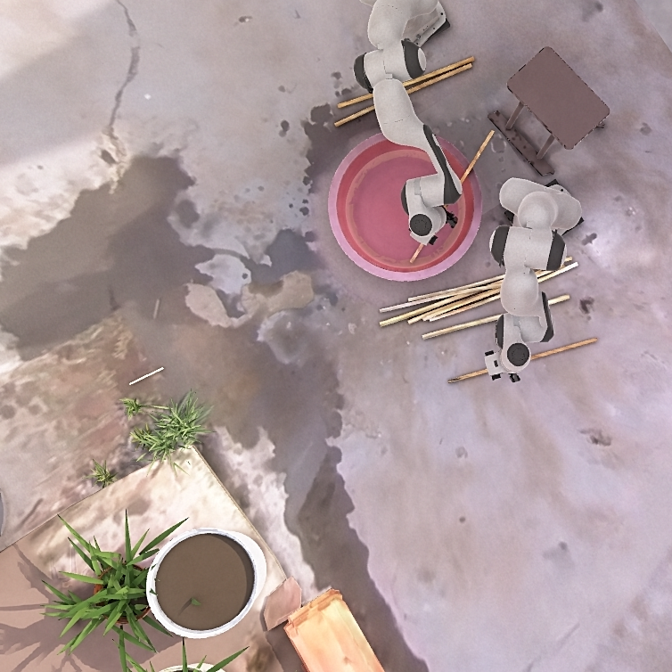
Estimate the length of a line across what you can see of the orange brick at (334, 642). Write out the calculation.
Real size: about 21.8 cm
Edges: (302, 661), (359, 628)
Apparent size = sqrt((359 - 302)^2 + (661 - 628)^2) = 66 px
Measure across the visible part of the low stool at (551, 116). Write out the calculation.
Real size: about 30.2 cm
Edges: (513, 75), (577, 144)
Apparent size = sqrt((577 - 513)^2 + (144 - 75)^2) = 94 px
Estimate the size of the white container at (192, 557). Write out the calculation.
Real size: about 34.4 cm
Edges: (171, 631), (235, 531)
Apparent size = sqrt((235 - 171)^2 + (631 - 531)^2) = 119 px
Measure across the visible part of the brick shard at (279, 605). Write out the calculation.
Real size: about 14.8 cm
Edges: (264, 618), (300, 588)
Apparent size = sqrt((300 - 264)^2 + (618 - 588)^2) = 47 px
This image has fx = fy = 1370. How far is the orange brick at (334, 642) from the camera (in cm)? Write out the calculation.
Distance = focal length * real size / apparent size = 1370 * 21.8 / 66 = 452.5 cm
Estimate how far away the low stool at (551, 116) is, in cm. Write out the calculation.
Distance = focal length * real size / apparent size = 1370 * 30.2 / 94 = 440.1 cm
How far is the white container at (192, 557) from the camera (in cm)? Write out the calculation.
Distance = focal length * real size / apparent size = 1370 * 34.4 / 119 = 396.0 cm
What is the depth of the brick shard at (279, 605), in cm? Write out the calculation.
Distance = focal length * real size / apparent size = 1370 * 14.8 / 47 = 431.4 cm
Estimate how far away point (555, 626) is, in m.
4.410
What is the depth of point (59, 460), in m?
4.457
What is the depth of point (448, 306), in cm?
450.1
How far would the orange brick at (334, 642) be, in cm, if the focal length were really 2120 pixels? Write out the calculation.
Distance = focal length * real size / apparent size = 2120 * 21.8 / 66 = 700.2 cm
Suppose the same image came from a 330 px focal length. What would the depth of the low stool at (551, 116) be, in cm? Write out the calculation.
Distance = focal length * real size / apparent size = 330 * 30.2 / 94 = 106.0 cm
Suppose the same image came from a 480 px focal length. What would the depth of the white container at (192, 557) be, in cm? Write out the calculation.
Distance = focal length * real size / apparent size = 480 * 34.4 / 119 = 138.8 cm
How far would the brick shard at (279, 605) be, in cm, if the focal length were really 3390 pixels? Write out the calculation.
Distance = focal length * real size / apparent size = 3390 * 14.8 / 47 = 1067.5 cm
